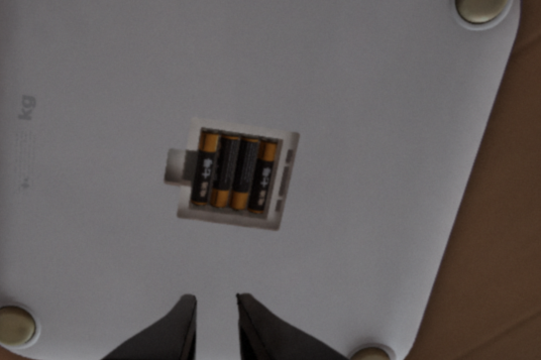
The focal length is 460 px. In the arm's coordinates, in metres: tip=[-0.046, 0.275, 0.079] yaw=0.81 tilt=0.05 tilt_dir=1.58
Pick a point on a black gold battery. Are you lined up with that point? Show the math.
Black gold battery: pixel (254, 196)
Going straight down, the gripper lands at: (207, 221)
Gap right in the picture ≈ 0.027 m
Gap up in the picture ≈ 0.013 m
Picture right, in the arm's axes = (cos(yaw), sin(yaw)) = (cos(0.81), sin(0.81)) = (0.689, 0.724)
Picture up, in the arm's axes = (-sin(yaw), cos(yaw)) = (-0.724, 0.689)
Move = gap right · picture right + gap up · picture up = 0.027 · (0.689, 0.724) + 0.013 · (-0.724, 0.689) = (0.009, 0.029) m
Target = tip + move = (-0.046, 0.275) + (0.009, 0.029) = (-0.037, 0.304) m
Length of the move = √(0.009² + 0.029²) = 0.030 m
Lined up (within 0.02 m)? 0.030 ≥ 0.02, so no
